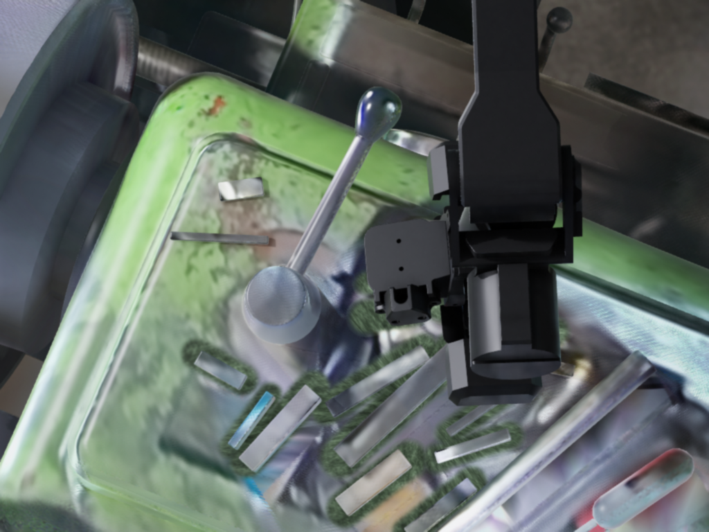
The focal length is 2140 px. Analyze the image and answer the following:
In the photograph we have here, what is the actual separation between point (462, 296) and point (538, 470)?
0.582 feet

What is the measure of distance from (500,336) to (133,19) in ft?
2.04

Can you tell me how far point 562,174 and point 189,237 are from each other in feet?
1.26

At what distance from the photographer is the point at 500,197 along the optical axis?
1295 millimetres

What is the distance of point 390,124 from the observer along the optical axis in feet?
5.11

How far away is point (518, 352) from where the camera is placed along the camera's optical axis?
1327 millimetres

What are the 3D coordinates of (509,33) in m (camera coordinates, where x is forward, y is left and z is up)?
(1.291, -0.093, 0.140)

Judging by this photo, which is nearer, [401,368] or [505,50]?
[505,50]

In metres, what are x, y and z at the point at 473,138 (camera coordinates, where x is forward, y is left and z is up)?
(1.293, -0.072, 0.077)

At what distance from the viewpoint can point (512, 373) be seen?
4.463 feet

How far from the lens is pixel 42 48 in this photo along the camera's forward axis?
161.7 centimetres

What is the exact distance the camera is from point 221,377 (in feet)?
5.16

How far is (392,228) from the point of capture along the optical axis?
144.3 cm

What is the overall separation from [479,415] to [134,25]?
50.3 centimetres

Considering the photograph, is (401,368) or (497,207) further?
(401,368)

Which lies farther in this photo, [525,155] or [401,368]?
[401,368]

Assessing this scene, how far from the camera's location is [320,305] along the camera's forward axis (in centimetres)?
157.9

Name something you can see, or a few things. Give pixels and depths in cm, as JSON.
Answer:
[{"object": "silvery metal bar", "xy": [487, 440], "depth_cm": 155.4}, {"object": "long silver steel rod", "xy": [607, 401], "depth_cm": 154.2}, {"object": "screwdriver", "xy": [642, 496], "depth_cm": 152.7}, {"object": "metal gear lever", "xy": [284, 311], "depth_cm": 153.2}, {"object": "large metal bar", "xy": [417, 394], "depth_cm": 155.9}, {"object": "rectangular block", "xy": [297, 415], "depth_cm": 155.1}]
